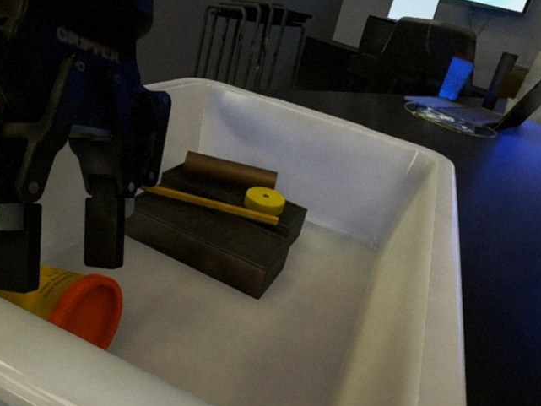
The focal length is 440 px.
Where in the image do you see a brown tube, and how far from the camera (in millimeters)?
[246, 174], 392 millimeters

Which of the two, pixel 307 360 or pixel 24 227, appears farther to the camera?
pixel 307 360

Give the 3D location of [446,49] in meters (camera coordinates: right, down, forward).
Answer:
(0.724, -0.634, 1.811)

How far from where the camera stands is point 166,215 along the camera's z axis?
0.336 meters

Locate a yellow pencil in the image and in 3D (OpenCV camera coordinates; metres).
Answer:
(159, 189), at (-0.089, -0.011, 0.356)

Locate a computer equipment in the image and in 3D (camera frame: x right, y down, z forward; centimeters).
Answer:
[482, 116], at (60.2, -24.7, 125.3)

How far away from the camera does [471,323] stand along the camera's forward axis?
0.357 metres

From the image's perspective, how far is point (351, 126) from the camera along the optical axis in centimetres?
41.2

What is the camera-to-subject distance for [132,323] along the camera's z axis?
0.892ft

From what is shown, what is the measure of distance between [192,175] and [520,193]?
0.562 m

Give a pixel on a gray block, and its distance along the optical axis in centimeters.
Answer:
[250,251], 32.1 centimeters

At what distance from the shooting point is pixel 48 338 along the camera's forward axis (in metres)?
0.121

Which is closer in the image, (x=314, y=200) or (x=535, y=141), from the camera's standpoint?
(x=314, y=200)

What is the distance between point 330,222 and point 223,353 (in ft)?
0.657

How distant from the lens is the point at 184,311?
29.1 cm

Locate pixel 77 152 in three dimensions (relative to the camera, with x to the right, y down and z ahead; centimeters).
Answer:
(-10.4, -2.7, 23.8)

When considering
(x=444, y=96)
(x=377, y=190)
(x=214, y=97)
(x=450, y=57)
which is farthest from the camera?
(x=450, y=57)

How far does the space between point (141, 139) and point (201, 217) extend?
3.89 inches

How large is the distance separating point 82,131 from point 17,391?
0.432 feet

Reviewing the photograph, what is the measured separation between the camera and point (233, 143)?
45.1 cm

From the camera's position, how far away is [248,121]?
1.448ft
